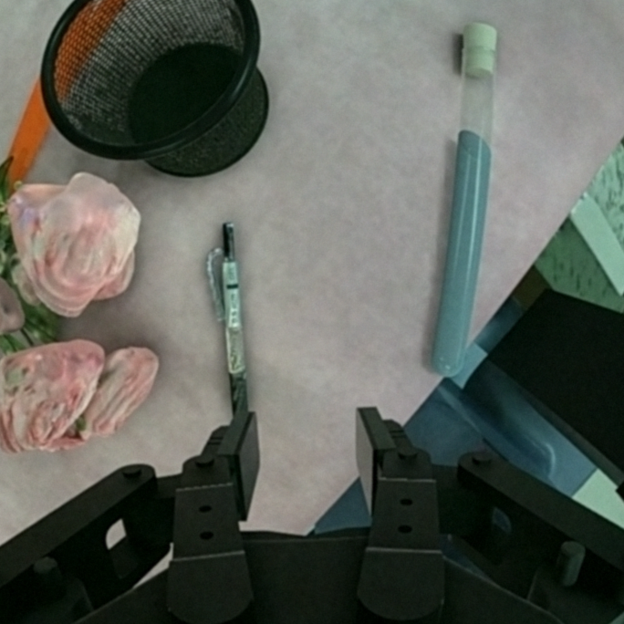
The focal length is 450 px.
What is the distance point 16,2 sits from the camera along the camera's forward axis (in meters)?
0.216

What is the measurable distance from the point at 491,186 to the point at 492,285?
0.060 meters

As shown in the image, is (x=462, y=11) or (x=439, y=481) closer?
(x=439, y=481)

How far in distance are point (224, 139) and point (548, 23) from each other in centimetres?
22.9

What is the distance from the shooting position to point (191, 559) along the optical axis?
2.32 inches

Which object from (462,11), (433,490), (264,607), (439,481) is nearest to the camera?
(264,607)

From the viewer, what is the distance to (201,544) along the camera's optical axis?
2.61 inches

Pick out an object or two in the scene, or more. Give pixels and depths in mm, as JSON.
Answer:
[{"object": "blue-grey tube", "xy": [455, 336], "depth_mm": 246}, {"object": "black mesh pen holder", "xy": [207, 130], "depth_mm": 153}]

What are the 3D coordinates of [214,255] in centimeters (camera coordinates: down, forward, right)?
(-3.3, 25.1, -5.5)

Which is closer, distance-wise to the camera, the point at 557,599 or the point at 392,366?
the point at 557,599

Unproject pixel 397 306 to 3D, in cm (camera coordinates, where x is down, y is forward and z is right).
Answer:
(-0.4, 26.3, 5.0)

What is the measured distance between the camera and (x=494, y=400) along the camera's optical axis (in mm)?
652

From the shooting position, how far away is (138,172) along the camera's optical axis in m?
0.244

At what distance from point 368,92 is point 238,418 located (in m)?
0.197

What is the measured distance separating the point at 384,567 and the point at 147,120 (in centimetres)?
25.6

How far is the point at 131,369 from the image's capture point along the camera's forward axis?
0.733 feet

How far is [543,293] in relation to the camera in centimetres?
59.8

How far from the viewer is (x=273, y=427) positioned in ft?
0.903
